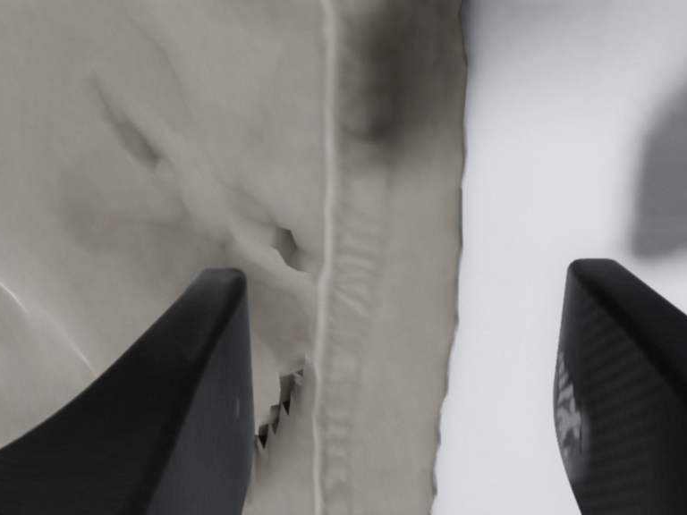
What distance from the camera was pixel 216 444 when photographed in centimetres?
9.7

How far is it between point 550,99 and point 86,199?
0.077m

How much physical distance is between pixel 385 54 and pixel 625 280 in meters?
0.045

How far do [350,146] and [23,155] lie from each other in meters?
0.055

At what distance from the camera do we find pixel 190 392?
85 mm

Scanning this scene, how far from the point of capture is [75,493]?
6.5cm

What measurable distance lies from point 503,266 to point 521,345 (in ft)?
0.043

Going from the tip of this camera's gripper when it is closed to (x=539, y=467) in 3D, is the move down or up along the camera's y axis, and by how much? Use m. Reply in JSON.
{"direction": "down", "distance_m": 0.026}

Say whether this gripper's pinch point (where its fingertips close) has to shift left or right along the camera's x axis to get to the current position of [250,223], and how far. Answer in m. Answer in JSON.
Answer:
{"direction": "left", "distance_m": 0.022}

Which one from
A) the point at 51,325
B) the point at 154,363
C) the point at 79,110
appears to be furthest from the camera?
the point at 51,325

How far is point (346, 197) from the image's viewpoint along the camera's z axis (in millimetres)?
145

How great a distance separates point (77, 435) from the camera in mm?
76

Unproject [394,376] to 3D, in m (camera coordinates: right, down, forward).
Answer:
(0.008, 0.019, 0.159)

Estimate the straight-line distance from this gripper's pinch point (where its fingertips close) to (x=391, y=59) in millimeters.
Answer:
34

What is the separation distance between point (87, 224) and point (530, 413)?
0.077 metres

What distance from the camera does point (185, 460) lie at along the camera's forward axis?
8.1 centimetres

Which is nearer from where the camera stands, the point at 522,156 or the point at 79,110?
the point at 522,156

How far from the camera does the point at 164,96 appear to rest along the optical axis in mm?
152

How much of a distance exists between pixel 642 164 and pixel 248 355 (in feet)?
0.181

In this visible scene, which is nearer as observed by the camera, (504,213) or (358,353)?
(504,213)

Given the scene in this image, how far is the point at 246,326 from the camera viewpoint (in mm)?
111

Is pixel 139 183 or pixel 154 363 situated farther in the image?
pixel 139 183

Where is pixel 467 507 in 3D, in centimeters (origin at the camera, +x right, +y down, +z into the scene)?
(2.1, 4.2, 17.0)

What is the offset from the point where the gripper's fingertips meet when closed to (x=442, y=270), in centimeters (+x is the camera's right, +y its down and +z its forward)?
(0.7, -0.5, 2.4)

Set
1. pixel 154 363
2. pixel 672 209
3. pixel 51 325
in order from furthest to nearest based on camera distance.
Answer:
pixel 51 325, pixel 672 209, pixel 154 363

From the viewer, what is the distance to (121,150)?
0.158m

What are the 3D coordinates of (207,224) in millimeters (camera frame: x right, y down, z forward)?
(-22, -5, 164)
